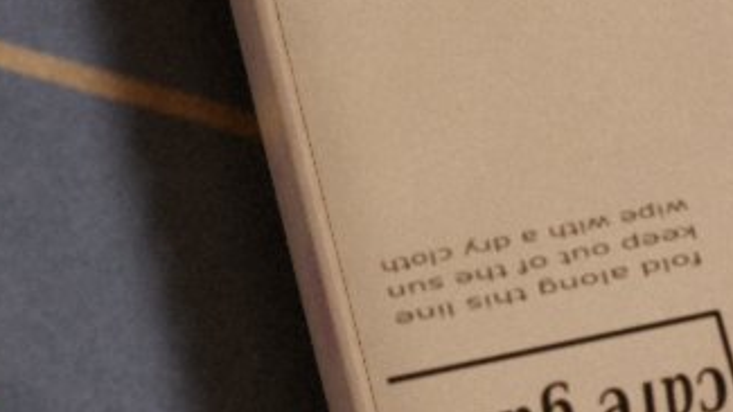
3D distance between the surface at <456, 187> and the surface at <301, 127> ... 5 centimetres.
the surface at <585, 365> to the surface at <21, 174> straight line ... 8 centimetres.
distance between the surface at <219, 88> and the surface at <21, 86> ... 3 centimetres.
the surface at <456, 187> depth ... 58 centimetres.
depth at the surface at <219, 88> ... 58 centimetres.
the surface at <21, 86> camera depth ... 58 centimetres.
